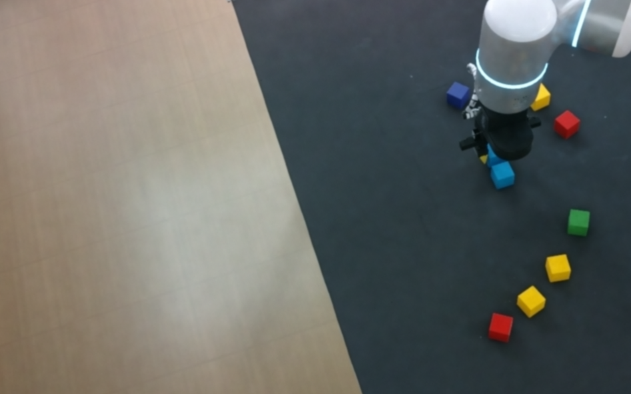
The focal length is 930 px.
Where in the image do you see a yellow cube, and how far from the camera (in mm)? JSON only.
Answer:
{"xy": [532, 305], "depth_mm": 1432}

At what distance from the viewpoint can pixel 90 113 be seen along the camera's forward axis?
2.76 meters

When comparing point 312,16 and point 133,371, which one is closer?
point 312,16

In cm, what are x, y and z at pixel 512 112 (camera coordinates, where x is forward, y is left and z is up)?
(139.2, -29.6, 12.7)

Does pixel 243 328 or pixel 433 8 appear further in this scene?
pixel 243 328

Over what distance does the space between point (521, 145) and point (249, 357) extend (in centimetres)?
109.7

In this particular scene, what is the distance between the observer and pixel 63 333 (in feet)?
7.85

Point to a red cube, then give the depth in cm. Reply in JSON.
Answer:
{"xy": [495, 329], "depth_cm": 141.9}

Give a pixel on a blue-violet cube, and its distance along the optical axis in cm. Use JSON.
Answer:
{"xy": [456, 95], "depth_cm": 165.8}

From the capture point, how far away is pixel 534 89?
1.36 meters

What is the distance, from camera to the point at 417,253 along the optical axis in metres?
1.54

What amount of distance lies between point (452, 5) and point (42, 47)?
1.59 m

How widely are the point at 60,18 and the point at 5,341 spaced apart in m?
1.11

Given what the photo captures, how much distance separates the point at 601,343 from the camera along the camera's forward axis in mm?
1418

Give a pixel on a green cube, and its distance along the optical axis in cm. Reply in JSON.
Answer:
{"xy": [573, 227], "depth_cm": 149.9}

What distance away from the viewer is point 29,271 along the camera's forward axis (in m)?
2.50

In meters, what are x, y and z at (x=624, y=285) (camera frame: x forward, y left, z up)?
(1.463, -0.489, -0.140)

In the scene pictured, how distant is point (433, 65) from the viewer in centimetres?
173.7

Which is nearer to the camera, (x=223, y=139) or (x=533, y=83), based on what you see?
(x=533, y=83)

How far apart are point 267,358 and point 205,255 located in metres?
0.35

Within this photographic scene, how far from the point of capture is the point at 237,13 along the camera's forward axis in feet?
6.12

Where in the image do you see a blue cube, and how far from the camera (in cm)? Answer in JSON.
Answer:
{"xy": [505, 175], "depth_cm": 155.9}
